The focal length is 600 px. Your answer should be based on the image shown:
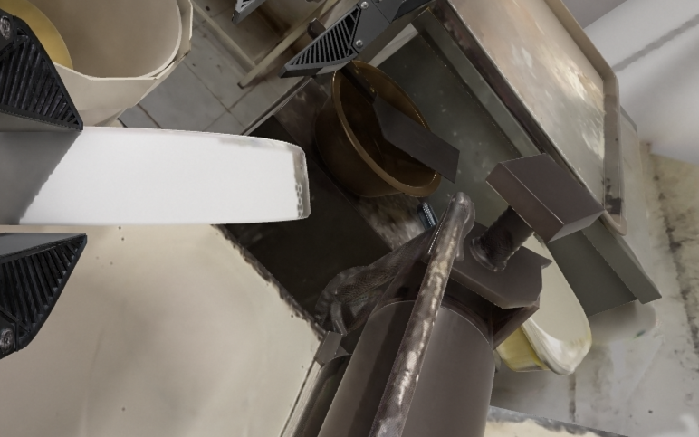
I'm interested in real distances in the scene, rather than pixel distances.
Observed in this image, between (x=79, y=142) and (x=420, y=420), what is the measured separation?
23.8 cm

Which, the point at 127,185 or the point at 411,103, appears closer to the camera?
the point at 127,185

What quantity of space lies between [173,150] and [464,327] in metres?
0.261

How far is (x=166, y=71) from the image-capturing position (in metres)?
0.327

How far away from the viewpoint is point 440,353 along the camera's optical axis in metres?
0.374

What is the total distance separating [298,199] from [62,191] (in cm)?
9.2

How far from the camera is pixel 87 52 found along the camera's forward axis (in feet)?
1.404

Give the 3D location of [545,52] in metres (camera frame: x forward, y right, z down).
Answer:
(1.072, 0.347, -0.297)

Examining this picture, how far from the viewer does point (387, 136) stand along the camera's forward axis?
71.5 cm

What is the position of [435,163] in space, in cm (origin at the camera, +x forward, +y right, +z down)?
(73.8, 10.3, -6.9)

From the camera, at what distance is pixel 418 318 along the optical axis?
0.328 meters

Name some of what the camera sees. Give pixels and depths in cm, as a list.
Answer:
- metal spatula (388,116): 73.4 cm

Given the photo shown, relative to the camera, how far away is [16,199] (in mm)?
177

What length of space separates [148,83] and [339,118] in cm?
32.8

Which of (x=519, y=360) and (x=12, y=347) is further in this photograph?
(x=519, y=360)

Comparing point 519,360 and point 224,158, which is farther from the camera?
point 519,360

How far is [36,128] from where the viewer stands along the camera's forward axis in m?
0.170

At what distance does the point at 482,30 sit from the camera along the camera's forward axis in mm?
866
